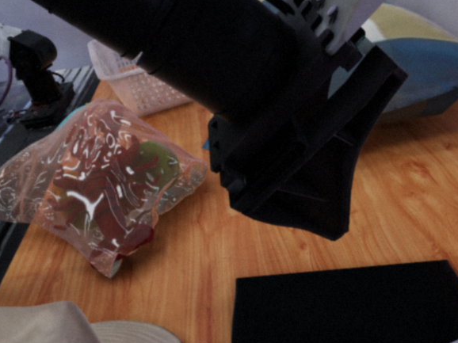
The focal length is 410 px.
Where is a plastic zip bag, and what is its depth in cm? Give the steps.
Location: (105, 161)
Edges: (59, 236), (138, 118)
Size in pixels = sqrt((138 - 59)^2 + (236 - 118)^2) = 142 px
Actual size: about 19.1 cm
Depth = focal length * actual size / size in pixels = 410 * 19.1 / 142 = 55.1 cm
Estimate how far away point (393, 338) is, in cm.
34.8
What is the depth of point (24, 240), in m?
0.57
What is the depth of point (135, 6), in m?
0.16
